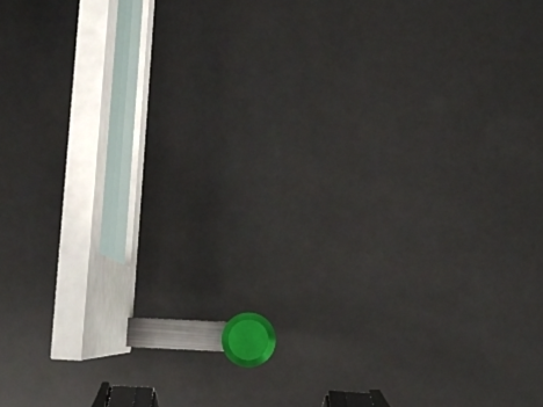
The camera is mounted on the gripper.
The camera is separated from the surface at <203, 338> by 8.7 in.
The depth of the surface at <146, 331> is 8.8 in.
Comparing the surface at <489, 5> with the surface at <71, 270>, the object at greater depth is the surface at <489, 5>.
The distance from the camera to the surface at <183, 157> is 10.8 in.
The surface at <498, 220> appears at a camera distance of 10.6 in.
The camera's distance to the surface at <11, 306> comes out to 10.3 in.
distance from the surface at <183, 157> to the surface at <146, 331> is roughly 3.2 in
